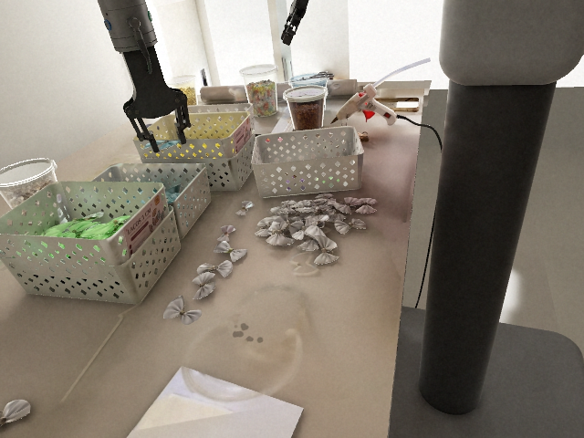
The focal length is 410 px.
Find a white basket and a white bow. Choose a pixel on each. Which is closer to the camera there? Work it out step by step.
White basket: pixel (306, 171), depth ≈ 65.1 cm
White bow: pixel (239, 254), depth ≈ 54.9 cm
Compare the depths: 54.9 < 65.1
Closer to the camera: white bow
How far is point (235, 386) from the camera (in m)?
0.38
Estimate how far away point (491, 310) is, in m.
0.69
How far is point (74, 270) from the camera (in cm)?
47.8
